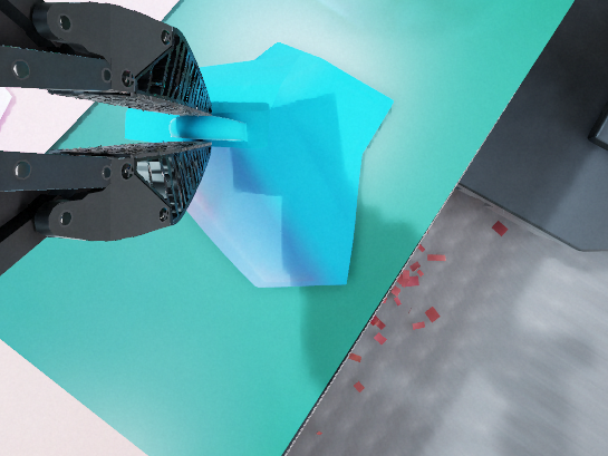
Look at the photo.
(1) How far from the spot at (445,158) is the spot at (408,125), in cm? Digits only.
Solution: 3.1
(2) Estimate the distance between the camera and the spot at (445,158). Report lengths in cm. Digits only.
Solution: 24.7
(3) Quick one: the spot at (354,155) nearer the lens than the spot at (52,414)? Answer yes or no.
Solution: Yes.
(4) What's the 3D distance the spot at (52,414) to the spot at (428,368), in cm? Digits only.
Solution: 82.7
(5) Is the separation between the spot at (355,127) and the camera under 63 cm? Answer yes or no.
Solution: Yes.
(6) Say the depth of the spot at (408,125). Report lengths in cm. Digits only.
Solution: 25.0
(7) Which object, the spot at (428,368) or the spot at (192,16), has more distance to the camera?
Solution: spot at (428,368)
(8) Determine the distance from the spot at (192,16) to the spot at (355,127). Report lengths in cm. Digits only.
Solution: 13.4
